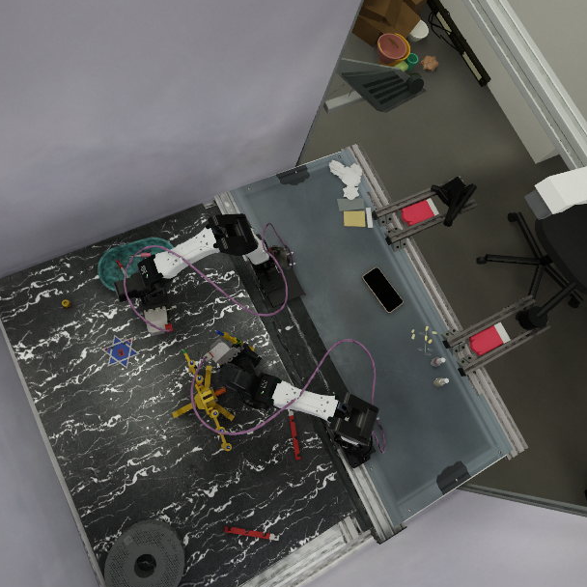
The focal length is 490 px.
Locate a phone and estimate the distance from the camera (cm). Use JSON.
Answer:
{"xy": [384, 293], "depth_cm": 169.1}

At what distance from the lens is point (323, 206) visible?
1745mm

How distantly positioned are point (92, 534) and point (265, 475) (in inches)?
19.34

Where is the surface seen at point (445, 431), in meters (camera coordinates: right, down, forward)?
(0.503, 0.454, 1.613)

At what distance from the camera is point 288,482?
147.7 cm

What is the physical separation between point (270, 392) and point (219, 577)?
0.580m

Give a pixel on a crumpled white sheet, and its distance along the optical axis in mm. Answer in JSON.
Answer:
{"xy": [353, 181], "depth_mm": 1785}

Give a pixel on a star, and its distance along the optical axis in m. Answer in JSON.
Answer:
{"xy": [125, 358], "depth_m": 1.472}

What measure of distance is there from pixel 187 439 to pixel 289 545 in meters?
0.426

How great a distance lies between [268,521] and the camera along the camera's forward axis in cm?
143.8

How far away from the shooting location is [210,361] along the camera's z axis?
60.07 inches

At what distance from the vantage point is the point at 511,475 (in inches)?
95.00

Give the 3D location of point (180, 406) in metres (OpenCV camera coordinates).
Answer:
(-0.340, 0.340, 1.473)

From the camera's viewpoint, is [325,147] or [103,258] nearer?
[103,258]

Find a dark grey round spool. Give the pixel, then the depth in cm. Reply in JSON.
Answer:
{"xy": [134, 539], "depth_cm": 130.2}

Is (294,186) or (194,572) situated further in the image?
(294,186)

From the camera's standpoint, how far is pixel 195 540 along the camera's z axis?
1.389 meters

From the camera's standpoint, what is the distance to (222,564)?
4.547 feet

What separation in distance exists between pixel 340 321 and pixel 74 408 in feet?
2.801

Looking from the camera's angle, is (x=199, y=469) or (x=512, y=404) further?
(x=512, y=404)

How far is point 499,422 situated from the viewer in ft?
5.454
